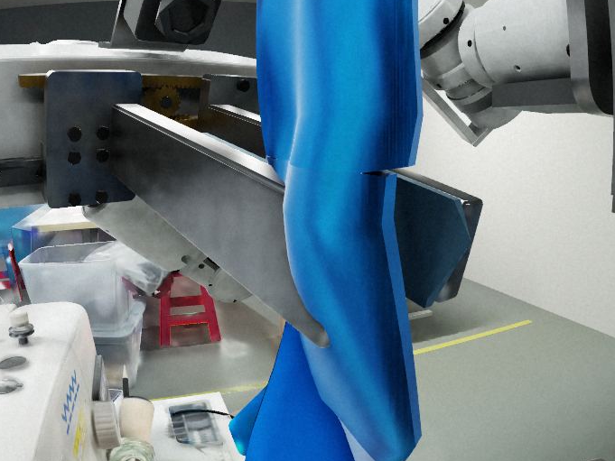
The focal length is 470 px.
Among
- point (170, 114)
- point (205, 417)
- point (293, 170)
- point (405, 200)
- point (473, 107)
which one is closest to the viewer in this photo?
point (293, 170)

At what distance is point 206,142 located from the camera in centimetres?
8.6

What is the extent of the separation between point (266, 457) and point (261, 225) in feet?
0.166

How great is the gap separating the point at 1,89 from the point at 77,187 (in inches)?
1.43

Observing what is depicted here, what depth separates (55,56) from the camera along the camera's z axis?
0.115 meters

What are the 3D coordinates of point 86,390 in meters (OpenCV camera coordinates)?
(-0.196, 0.141, 0.372)

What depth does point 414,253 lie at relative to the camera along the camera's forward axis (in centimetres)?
8.0

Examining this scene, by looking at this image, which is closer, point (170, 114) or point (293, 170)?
point (293, 170)

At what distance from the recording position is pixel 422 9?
0.415 metres

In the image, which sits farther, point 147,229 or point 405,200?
point 147,229

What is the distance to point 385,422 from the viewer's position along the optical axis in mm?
66

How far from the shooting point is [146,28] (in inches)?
4.78

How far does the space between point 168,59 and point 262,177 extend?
0.091 m

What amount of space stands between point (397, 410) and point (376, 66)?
48mm

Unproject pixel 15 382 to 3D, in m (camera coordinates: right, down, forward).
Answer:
(-0.200, 0.104, 0.271)

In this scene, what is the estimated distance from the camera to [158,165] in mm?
97

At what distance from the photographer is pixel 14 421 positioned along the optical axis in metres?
0.228
